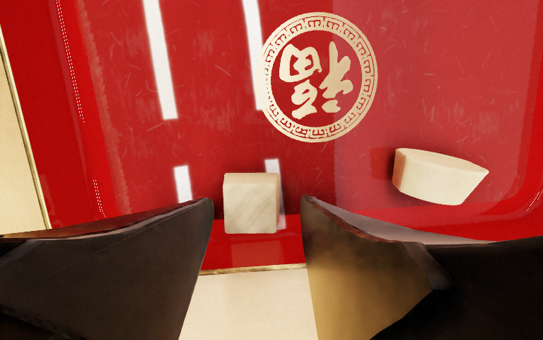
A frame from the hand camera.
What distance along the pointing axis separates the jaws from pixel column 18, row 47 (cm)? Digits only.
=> 2.6
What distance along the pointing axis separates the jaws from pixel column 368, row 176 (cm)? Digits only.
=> 1.3
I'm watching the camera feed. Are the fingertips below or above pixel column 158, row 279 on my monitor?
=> above
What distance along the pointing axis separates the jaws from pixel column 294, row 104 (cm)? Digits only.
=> 3.0
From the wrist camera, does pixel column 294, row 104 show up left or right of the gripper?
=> right
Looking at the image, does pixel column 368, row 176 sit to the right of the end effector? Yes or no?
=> yes
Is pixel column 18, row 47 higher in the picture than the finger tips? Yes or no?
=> yes
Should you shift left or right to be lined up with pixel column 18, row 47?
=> left
